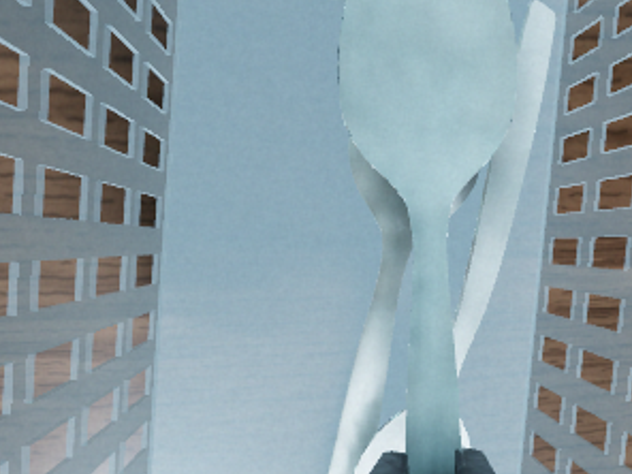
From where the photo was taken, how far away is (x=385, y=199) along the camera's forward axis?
13.3cm

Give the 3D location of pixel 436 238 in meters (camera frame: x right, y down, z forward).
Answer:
(0.023, 0.000, 0.100)

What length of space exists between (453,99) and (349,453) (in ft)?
0.288

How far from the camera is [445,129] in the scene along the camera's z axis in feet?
0.367

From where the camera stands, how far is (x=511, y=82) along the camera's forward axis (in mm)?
105

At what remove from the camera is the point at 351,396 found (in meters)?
0.136

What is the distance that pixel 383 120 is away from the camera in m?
0.114

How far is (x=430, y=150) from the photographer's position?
0.110 metres

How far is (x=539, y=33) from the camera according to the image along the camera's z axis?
5.43 inches

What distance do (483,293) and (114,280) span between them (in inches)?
3.56

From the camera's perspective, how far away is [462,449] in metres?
0.089

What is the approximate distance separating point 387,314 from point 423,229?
4.0 centimetres

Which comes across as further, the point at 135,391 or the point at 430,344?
the point at 135,391

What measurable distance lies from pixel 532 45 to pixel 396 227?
0.059 metres

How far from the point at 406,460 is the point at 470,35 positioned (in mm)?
86

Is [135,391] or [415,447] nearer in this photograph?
[415,447]

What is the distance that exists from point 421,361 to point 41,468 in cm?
10.2

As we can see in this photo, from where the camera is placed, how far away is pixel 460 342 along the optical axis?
131 mm

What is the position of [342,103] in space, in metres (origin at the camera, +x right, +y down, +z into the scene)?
(0.006, -0.026, 0.111)

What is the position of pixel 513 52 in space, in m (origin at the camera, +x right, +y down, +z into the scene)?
(0.040, -0.036, 0.106)
